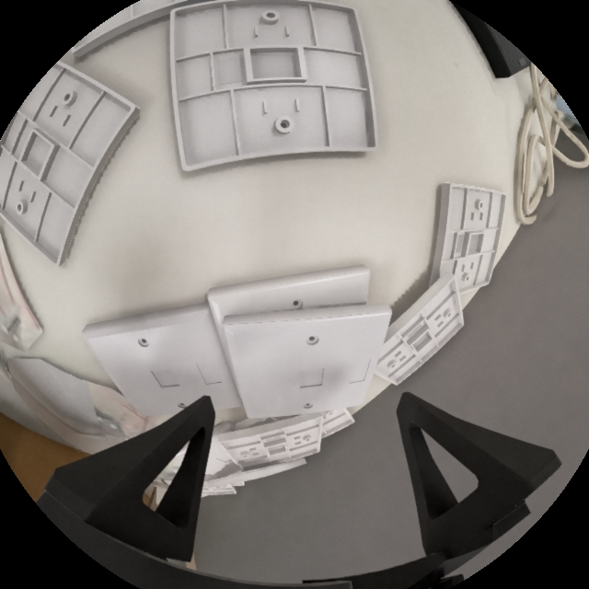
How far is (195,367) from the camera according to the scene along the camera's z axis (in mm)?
124

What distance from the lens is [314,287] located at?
4.61 inches

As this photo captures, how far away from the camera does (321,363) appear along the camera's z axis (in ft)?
0.408

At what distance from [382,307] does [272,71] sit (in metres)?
0.128

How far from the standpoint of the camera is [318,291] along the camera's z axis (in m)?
0.119

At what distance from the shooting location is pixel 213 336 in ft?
0.383

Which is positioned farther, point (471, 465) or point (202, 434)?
point (202, 434)

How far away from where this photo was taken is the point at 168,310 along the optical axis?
0.110 m

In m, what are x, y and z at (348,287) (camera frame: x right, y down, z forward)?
(0.029, -0.004, 0.123)

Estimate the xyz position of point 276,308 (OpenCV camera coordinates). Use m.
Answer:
(-0.009, 0.007, 0.118)

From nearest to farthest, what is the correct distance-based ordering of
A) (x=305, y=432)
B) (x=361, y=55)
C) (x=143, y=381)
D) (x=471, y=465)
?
(x=471, y=465) < (x=361, y=55) < (x=143, y=381) < (x=305, y=432)

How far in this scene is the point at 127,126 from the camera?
0.060m

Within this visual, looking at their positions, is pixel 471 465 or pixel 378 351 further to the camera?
pixel 378 351

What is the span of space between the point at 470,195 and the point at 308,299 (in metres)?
0.140

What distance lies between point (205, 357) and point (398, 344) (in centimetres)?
13.2

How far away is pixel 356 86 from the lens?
7.5 cm

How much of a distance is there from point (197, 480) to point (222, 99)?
0.157m

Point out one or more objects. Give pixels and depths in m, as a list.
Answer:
- white faceplate (293,381): 0.130 m
